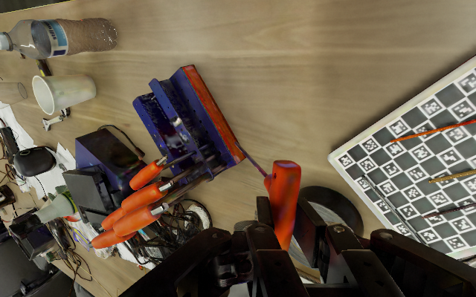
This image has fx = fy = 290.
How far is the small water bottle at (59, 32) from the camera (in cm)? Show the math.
Real size ≈ 6.4 cm
Opposite edges: (59, 18), (60, 56)
Size in pixels = √((60 - 59)² + (56 - 18)²) = 38 px
Depth = focal length · real size / size in pixels = 290 · 6.4 / 38 = 48.8 cm
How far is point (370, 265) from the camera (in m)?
0.094
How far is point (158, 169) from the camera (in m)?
0.353
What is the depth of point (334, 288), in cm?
9.3
